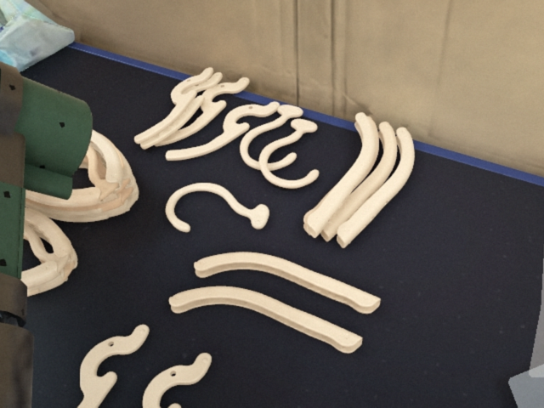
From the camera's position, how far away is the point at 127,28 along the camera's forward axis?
0.628 metres

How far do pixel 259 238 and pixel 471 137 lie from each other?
193 mm

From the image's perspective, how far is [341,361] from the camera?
409 millimetres

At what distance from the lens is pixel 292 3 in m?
0.523

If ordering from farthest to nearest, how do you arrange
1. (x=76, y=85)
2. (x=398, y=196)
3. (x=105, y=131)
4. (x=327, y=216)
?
(x=76, y=85), (x=105, y=131), (x=398, y=196), (x=327, y=216)

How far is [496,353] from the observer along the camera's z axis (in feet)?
1.339

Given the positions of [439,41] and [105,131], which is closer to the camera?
[439,41]

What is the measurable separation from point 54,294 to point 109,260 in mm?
44

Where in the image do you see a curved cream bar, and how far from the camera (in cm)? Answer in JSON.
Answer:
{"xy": [347, 234], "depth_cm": 46.3}

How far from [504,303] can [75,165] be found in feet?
0.944

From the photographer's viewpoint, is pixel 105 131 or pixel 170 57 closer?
pixel 105 131

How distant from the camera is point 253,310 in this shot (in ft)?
1.434

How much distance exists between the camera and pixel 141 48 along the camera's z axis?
63.9 centimetres

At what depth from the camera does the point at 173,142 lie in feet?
1.800

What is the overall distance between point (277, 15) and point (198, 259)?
0.216 metres

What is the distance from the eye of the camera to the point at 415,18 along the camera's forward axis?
47.3 centimetres

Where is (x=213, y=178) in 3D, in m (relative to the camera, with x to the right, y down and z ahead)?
(-0.047, -0.021, 0.521)

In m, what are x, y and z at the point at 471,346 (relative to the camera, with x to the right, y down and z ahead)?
(0.126, 0.090, 0.412)
